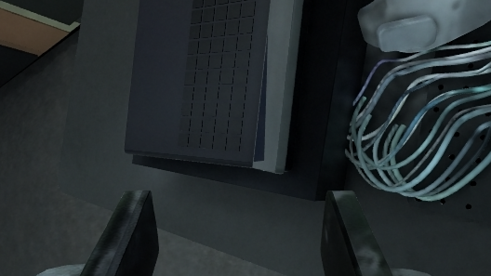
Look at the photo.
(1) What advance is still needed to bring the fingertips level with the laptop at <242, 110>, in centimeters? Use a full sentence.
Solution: Ignoring sideways offset, the laptop at <242, 110> is ahead of the fingertips along the gripper's pointing direction by 33.0 cm.
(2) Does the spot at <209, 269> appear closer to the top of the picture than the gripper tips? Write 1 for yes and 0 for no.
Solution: 0.
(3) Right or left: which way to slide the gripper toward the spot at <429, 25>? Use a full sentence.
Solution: From the hand's current position, the spot at <429, 25> is to the right.
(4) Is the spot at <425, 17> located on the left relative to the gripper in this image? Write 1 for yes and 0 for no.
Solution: 0
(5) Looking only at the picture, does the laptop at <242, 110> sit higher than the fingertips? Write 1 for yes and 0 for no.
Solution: 1.
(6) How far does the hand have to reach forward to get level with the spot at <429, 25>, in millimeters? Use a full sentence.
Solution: Along the gripper's pointing direction, the spot at <429, 25> lies ahead of the fingertips by 317 mm.
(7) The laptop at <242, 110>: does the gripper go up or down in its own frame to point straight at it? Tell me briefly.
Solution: Move down.
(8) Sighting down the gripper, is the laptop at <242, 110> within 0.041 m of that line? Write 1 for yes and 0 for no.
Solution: 0
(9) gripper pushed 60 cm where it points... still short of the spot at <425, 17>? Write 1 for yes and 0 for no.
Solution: 0
